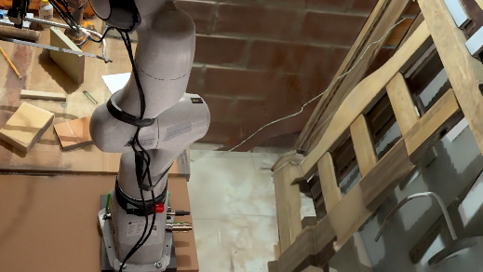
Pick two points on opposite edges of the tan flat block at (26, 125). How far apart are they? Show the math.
Real span ≈ 9.9 cm
Opposite edges: (13, 114), (40, 137)
Span in pixels = √((40 - 13)² + (137 - 114)²) = 35 px
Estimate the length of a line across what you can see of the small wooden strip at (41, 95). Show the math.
Real span ≈ 12.7 cm
Opposite edges: (20, 93), (66, 98)
Span in pixels = √((66 - 20)² + (98 - 93)²) = 46 px
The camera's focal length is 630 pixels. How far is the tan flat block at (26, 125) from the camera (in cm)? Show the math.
Distance = focal length · real span / span in pixels = 630 · 9.9 / 35 = 178.2 cm
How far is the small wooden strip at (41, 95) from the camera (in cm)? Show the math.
Distance = focal length · real span / span in pixels = 630 · 12.7 / 46 = 173.9 cm
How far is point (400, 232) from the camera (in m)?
2.268
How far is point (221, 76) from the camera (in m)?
2.446
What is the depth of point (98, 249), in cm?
146.7
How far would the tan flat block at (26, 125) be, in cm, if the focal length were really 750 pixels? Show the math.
Distance = focal length · real span / span in pixels = 750 · 9.9 / 35 = 212.1 cm
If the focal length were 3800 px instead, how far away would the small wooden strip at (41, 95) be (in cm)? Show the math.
Distance = focal length · real span / span in pixels = 3800 · 12.7 / 46 = 1049.1 cm
